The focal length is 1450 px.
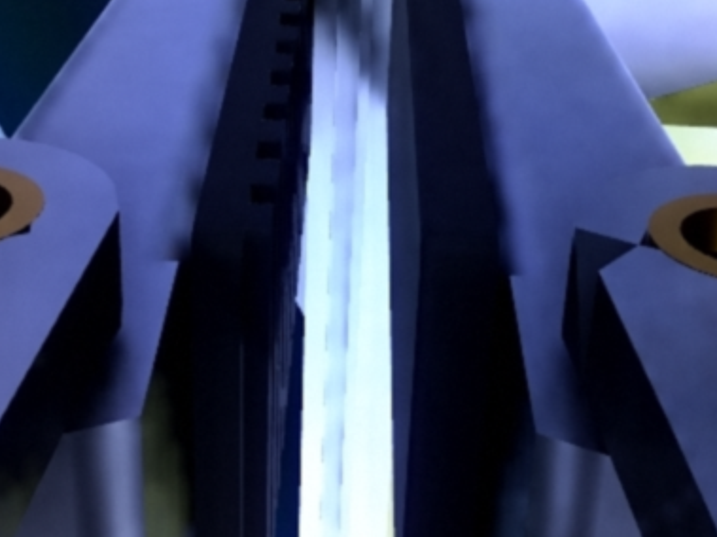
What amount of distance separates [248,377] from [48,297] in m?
0.020

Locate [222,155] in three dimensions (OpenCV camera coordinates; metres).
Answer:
(-0.006, -0.005, 0.062)

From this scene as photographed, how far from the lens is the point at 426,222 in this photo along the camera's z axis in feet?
0.187

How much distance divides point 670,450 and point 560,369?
11 millimetres

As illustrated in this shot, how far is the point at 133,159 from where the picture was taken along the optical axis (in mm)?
59

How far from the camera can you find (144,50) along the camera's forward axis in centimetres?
7.0

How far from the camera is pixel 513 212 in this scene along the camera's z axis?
0.057m

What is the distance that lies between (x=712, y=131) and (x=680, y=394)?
0.534ft

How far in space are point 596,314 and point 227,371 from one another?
2.0cm

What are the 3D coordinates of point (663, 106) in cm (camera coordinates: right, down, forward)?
(4.4, -2.4, 21.1)

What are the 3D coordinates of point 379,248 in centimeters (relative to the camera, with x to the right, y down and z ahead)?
(0.2, -0.2, 12.4)

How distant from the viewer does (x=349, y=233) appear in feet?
0.404

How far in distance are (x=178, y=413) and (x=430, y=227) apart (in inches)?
0.48

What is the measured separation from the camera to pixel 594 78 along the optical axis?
69 mm

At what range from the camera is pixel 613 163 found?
6.0 cm

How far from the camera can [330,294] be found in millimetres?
126

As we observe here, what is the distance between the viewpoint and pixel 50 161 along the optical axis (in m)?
0.048
